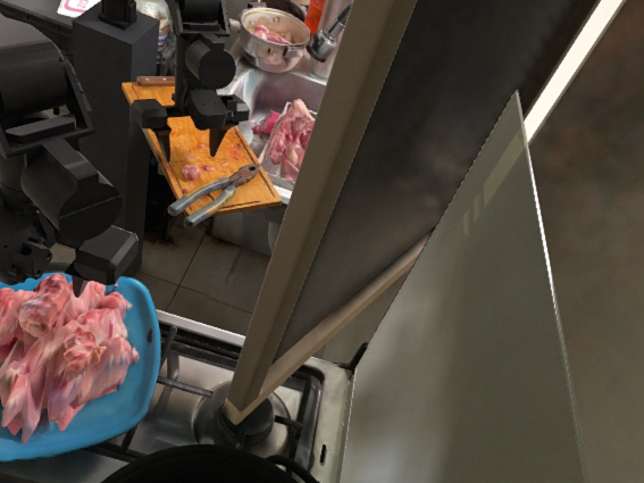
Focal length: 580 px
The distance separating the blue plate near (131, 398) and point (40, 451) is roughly 4.2 inches.
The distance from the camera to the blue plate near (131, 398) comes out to 25.9 inches.
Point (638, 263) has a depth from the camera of 17.4 inches.
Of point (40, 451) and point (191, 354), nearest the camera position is point (40, 451).
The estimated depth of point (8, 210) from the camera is 20.8 inches.
